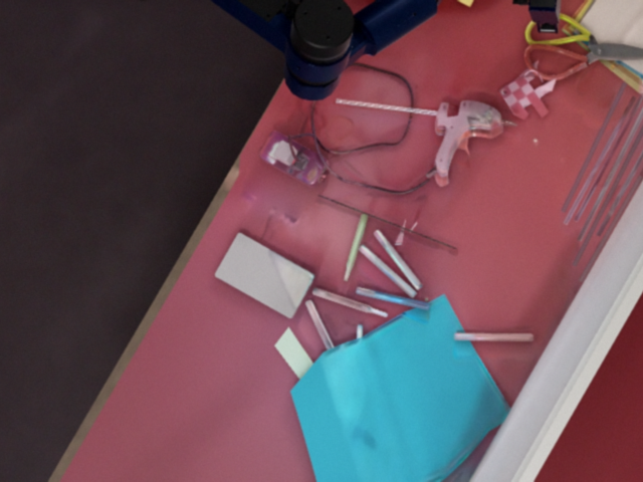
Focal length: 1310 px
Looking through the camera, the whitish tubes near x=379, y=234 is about 213 cm away.
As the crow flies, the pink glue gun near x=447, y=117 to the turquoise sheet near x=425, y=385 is 43 cm.
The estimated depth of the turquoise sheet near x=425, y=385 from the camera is 211 cm.
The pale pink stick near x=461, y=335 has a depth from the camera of 210 cm.
